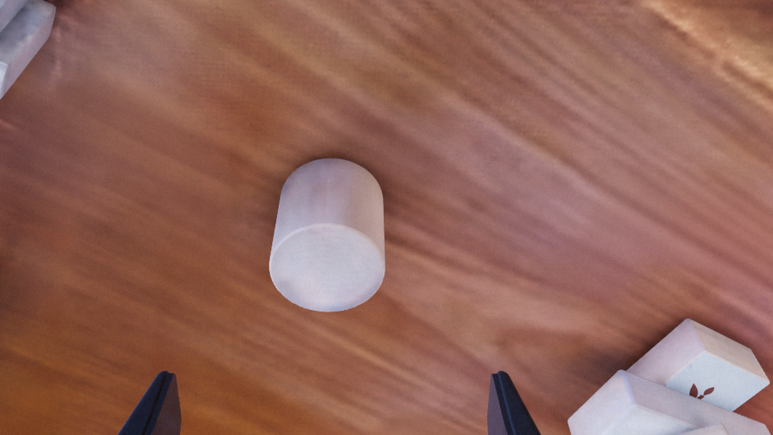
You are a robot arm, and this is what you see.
Relative to the gripper, is the stove knob at x=7, y=29 on the left? True or false? True.
I'd like to know the vertical offset, gripper frame, from my fingers' line to the stove knob at x=7, y=29. In centimetres, please. The stove knob at x=7, y=29 is 5.7cm up.
How far does the small cylinder sit from the gripper fingertips (centimetres)? It's 5.0cm.
Along the approach direction, how far is the block at x=715, y=374 past the fingertips (centimetres)? I'd say 7.7cm.
